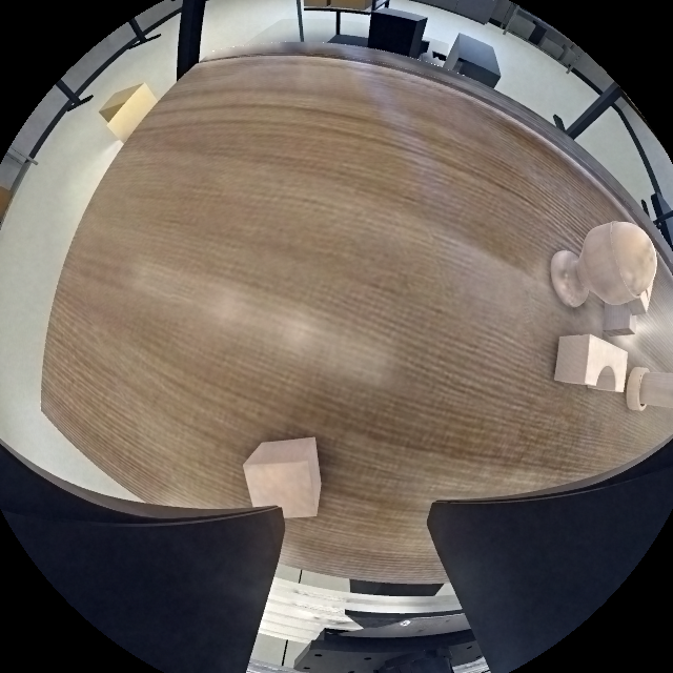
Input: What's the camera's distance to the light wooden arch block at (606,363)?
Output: 10.1 centimeters
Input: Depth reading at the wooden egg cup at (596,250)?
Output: 8.7 centimeters
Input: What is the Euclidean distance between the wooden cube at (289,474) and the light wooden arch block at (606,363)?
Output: 19.5 centimeters
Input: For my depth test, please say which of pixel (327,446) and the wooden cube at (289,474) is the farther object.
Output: Pixel (327,446)
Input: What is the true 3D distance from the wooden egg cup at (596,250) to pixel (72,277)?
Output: 36.7 centimeters
